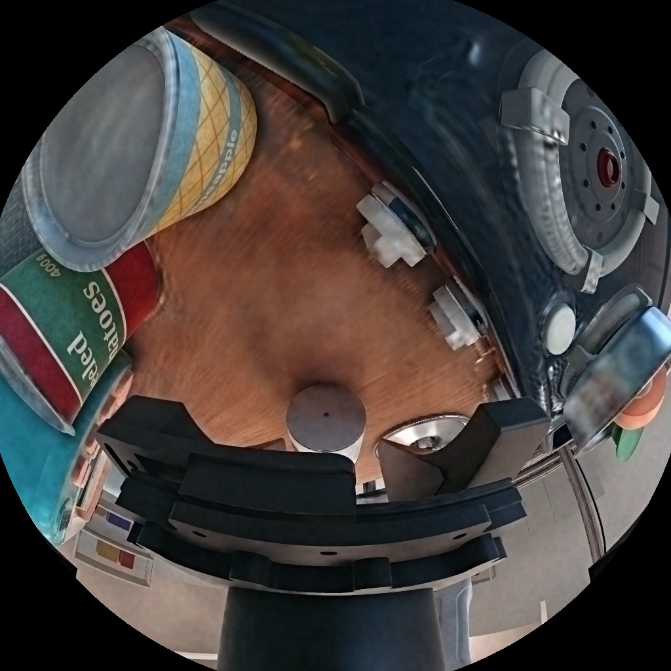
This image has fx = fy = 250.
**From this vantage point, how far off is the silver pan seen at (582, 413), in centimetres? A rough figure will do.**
7 centimetres.

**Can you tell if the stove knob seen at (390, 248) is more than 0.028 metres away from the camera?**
Yes.

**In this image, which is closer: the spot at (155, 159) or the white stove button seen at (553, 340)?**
The spot at (155, 159).

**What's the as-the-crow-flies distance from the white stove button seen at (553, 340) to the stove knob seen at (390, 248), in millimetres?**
76 millimetres.

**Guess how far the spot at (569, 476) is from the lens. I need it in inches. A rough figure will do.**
9 inches.

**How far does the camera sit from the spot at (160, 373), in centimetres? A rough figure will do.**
15 centimetres.

